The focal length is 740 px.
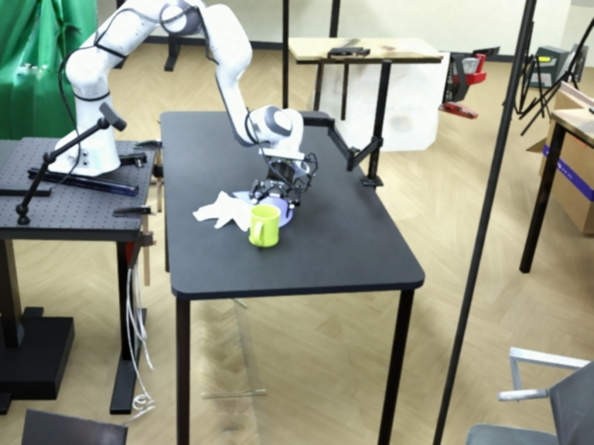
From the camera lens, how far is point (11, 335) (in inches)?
103.17

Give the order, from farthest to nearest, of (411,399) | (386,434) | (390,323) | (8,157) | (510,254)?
1. (510,254)
2. (390,323)
3. (411,399)
4. (8,157)
5. (386,434)

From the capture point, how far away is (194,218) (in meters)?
2.245

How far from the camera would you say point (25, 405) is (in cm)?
252.2

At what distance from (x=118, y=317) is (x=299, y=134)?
4.000 ft

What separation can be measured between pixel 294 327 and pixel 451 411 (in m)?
0.717

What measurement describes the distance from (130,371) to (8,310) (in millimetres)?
471

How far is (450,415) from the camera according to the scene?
2.623m

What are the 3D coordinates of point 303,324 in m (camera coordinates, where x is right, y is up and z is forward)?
(0.027, -0.419, 3.030)

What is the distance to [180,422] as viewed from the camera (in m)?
2.163

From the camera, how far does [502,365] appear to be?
2885mm

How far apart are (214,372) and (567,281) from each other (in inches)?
68.90

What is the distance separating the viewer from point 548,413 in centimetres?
266.4

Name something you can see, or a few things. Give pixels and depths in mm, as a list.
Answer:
- crumpled white sheet (240, 213): 2239 mm
- yellow green mug (258, 220): 2081 mm

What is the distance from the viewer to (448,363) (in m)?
2.875

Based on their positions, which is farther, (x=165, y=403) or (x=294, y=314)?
(x=294, y=314)

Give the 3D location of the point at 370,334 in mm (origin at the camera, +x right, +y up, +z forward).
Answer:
(296, -456, 3002)

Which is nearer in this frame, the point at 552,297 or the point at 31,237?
the point at 31,237
